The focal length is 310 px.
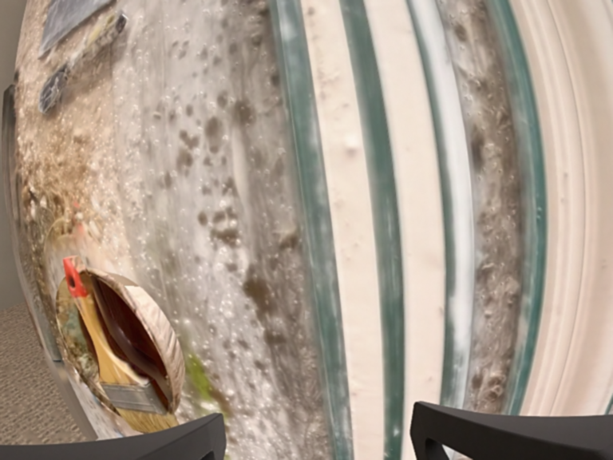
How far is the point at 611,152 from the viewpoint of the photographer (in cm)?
15.4

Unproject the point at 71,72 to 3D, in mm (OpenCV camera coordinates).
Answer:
(-289, -193, 268)

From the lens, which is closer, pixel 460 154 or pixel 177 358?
pixel 460 154

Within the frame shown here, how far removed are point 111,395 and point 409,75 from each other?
16.65 inches

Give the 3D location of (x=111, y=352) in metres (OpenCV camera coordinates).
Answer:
(-0.195, 0.123, 0.250)

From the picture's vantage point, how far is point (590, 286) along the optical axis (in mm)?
176

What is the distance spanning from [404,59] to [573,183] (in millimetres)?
156

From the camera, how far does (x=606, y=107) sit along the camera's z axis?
14.9 centimetres

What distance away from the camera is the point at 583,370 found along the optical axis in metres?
0.18

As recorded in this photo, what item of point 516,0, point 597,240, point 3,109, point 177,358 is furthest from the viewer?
point 3,109

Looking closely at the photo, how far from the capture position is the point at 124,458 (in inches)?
1.45

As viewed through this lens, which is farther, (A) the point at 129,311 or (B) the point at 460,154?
(A) the point at 129,311

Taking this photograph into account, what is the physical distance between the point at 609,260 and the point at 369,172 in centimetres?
22.1

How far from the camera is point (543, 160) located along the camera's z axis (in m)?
0.17

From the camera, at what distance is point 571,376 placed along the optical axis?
0.19m

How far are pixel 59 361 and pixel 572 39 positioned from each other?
0.78m

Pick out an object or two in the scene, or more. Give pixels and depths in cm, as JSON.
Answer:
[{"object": "paintbrush", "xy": [146, 412], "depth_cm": 25.3}, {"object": "small utensil", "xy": [101, 47], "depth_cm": 25.4}]

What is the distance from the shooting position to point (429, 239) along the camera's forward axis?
0.20 meters
